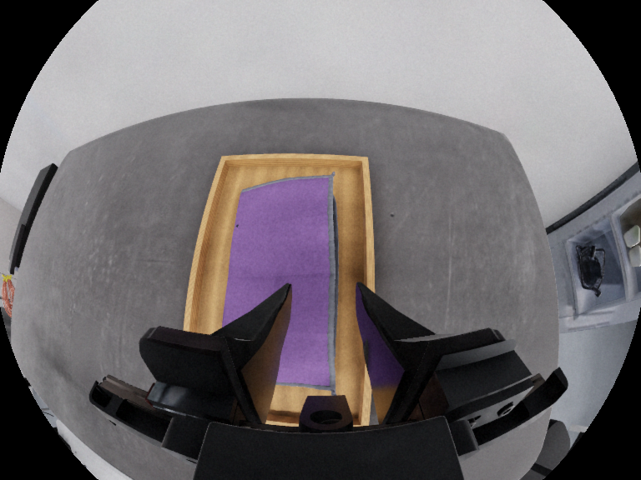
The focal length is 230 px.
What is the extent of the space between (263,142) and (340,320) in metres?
0.28

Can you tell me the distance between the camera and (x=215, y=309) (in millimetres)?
225

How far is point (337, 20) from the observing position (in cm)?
21.5

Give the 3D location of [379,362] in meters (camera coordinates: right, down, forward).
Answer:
(0.022, 0.046, 0.074)

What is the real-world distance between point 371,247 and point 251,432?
220 mm

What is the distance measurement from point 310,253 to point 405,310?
0.416 ft

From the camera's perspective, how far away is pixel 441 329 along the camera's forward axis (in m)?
0.22

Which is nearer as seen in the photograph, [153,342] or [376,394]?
[153,342]

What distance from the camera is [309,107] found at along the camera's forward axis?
0.35m

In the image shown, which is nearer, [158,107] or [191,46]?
[191,46]

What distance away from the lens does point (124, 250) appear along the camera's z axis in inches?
10.06

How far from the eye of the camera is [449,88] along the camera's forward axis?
11.77 inches

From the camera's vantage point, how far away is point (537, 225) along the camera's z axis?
275 mm

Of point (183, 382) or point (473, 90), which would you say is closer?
point (183, 382)

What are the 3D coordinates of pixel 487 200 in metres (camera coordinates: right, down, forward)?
(0.268, -0.063, 0.288)

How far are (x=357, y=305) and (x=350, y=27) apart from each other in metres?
0.37

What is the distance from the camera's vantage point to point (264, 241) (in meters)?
0.23
